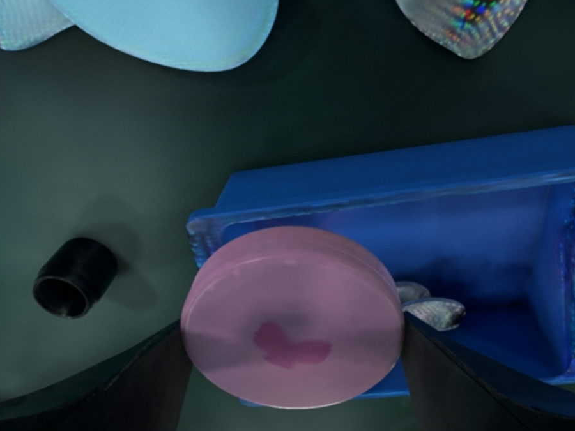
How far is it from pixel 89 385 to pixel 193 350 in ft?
0.170

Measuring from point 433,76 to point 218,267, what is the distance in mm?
141

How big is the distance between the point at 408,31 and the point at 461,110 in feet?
0.156

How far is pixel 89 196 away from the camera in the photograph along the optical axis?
0.240 metres

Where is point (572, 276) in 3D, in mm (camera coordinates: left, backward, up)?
(-145, -204, -31)

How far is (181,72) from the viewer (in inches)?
7.86

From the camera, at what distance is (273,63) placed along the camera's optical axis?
19.5 centimetres

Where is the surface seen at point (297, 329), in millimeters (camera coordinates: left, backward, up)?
(-3, -129, -36)

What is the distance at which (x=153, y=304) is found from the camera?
28.4 centimetres

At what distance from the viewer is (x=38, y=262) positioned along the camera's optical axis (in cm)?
27.0

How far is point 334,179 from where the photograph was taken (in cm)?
19.4

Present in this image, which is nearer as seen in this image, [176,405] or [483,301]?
[176,405]

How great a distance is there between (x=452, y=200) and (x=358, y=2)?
0.114 metres

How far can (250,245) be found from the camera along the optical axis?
0.122m

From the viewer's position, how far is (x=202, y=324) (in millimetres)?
130

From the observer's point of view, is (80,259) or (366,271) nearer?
(366,271)

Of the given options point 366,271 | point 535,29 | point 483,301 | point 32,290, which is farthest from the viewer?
point 483,301
